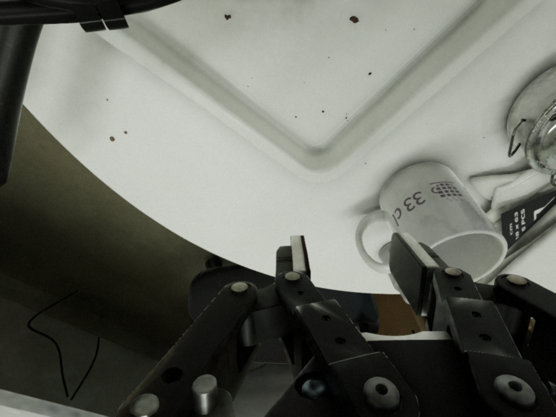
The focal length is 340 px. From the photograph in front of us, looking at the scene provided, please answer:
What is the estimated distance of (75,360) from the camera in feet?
5.150

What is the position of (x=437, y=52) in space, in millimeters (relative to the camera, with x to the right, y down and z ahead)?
(120, -117, 253)

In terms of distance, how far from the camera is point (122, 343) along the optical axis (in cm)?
179.2

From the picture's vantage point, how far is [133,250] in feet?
4.724

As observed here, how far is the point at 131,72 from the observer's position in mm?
262

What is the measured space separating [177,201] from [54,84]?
0.145 metres

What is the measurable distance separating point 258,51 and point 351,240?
247 millimetres

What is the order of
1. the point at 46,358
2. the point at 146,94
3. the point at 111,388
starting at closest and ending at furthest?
the point at 146,94 < the point at 46,358 < the point at 111,388

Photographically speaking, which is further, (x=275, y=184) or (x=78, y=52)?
(x=275, y=184)

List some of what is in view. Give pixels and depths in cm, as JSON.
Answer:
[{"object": "lidded metal container", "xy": [536, 97], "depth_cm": 27.9}, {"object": "white mug", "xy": [461, 244], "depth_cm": 33.9}]

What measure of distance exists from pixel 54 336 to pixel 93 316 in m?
0.201

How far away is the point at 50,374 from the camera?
1.459 m

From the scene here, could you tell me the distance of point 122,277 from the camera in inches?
61.19

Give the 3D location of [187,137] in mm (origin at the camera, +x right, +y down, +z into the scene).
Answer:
(-82, -64, 303)

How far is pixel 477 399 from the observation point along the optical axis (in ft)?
0.220

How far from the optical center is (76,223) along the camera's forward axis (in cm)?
131.3

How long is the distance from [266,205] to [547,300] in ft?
0.920

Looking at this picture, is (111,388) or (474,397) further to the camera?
(111,388)
